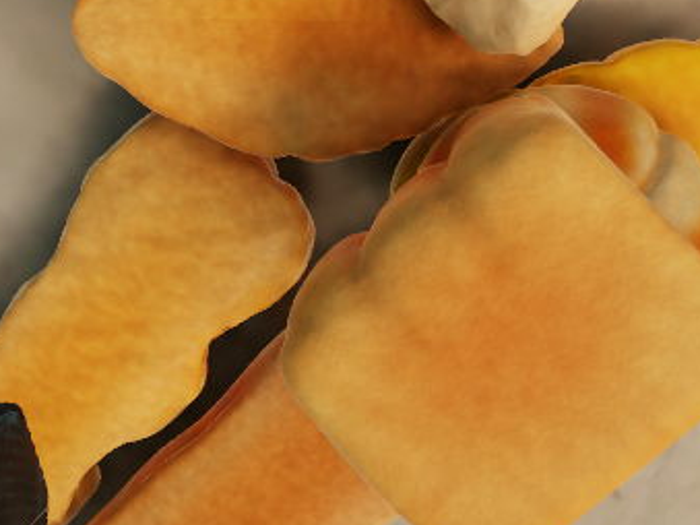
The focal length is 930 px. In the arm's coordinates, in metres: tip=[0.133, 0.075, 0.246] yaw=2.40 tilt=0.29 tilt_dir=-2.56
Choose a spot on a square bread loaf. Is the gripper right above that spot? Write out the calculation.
Square bread loaf: at (531, 319)
Spot straight below the gripper: (411, 132)
Gap right in the image ≈ 0.022 m
Gap up in the image ≈ -0.024 m
Image right, in the arm's axes = (cos(yaw), sin(yaw)) = (cos(2.40), sin(2.40)) = (-0.737, 0.675)
Image up, in the arm's axes = (-sin(yaw), cos(yaw)) = (-0.675, -0.737)
Move = gap right × image right + gap up × image up = 0.022 × (-0.737, 0.675) + (-0.024) × (-0.675, -0.737) = (0.000, 0.033) m
Target = tip + move = (0.133, 0.075) + (0.000, 0.033) = (0.133, 0.108) m
Distance to move = √(0.000² + 0.033²) = 0.033 m
Lined up (within 0.02 m)? 0.033 ≥ 0.02, so no
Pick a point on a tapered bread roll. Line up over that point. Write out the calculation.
Tapered bread roll: at (255, 1)
Spot straight below the gripper: (411, 132)
Gap right in the image ≈ -0.041 m
Gap up in the image ≈ 0.039 m
Image right, in the arm's axes = (cos(yaw), sin(yaw)) = (cos(2.40), sin(2.40)) = (-0.737, 0.675)
Image up, in the arm's axes = (-sin(yaw), cos(yaw)) = (-0.675, -0.737)
Move = gap right × image right + gap up × image up = -0.041 × (-0.737, 0.675) + 0.039 × (-0.675, -0.737) = (0.004, -0.056) m
Target = tip + move = (0.133, 0.075) + (0.004, -0.056) = (0.137, 0.019) m
Distance to move = √(0.004² + (-0.056)²) = 0.056 m
Lined up to begin with (within 0.02 m)? 0.056 ≥ 0.02, so no
